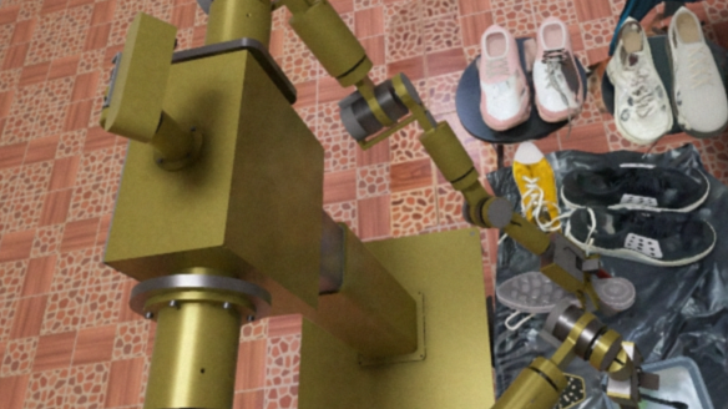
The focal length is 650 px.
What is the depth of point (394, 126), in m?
1.266
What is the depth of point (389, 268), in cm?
175.2
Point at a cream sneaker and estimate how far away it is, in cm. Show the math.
Position in the image: (704, 91)
Edge pixels: (675, 13), (709, 138)
Apparent span = sqrt((709 - 675)^2 + (138 - 13)^2) = 130 px
Real span ≈ 32.5 cm
Depth = focal length * real span / apparent span = 650 * 32.5 / 130 = 162.5 cm
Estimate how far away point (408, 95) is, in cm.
120.9
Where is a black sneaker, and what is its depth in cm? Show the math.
Position in the image: (697, 238)
Edge pixels: (568, 224), (714, 244)
Apparent span = sqrt((714 - 568)^2 + (244 - 224)^2) = 147 px
Real span ≈ 31.7 cm
Depth = focal length * real span / apparent span = 650 * 31.7 / 147 = 140.2 cm
